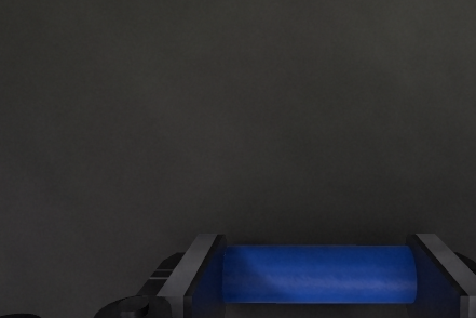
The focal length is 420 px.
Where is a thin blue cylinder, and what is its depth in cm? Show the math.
Pixel: (375, 273)
Endpoints: (222, 274), (416, 274)
Size in pixels = 416 - 222 = 194 px
Actual size: about 4.8 cm
Depth = focal length * actual size / size in pixels = 420 * 4.8 / 194 = 10.4 cm
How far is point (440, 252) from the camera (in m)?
0.097
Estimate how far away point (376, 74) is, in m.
0.123
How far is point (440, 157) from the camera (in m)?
0.124
